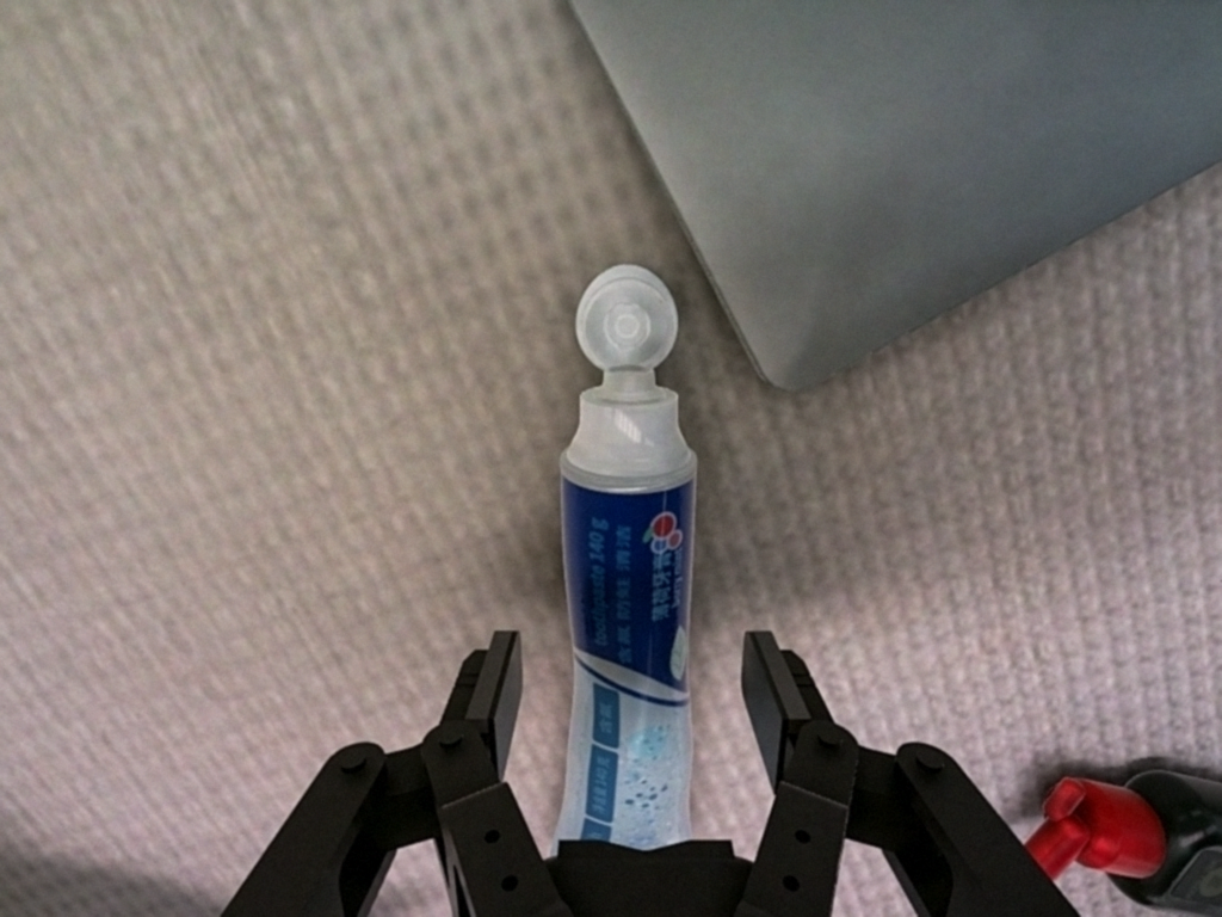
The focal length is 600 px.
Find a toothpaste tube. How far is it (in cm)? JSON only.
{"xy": [605, 572], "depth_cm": 15.8}
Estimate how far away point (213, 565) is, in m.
0.201
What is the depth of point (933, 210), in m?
0.154
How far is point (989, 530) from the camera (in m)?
0.198
